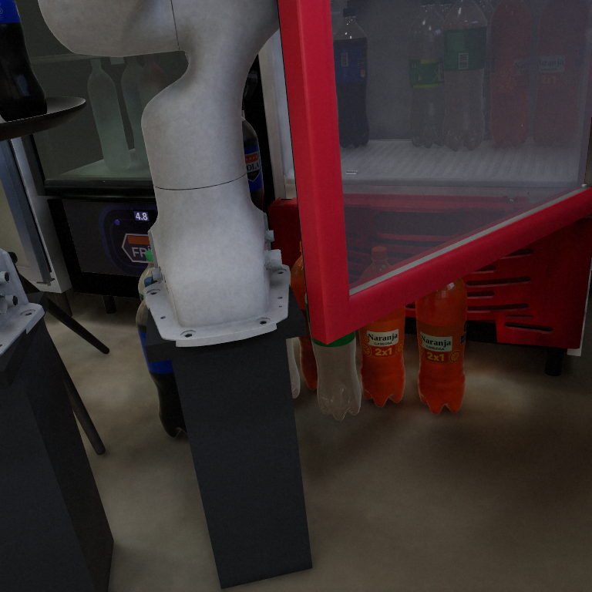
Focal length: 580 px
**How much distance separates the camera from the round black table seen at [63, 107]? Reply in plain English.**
Around 1.181 m.

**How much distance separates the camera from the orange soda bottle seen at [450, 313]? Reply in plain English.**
Around 1.068 m.

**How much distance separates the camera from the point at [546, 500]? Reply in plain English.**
Around 0.959 m.

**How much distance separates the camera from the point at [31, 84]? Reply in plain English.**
Around 1.026 m.

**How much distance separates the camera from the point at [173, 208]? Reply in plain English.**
Around 0.644 m.

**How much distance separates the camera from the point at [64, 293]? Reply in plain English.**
Around 1.757 m.

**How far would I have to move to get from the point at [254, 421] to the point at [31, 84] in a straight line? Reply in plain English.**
roughly 0.732 m

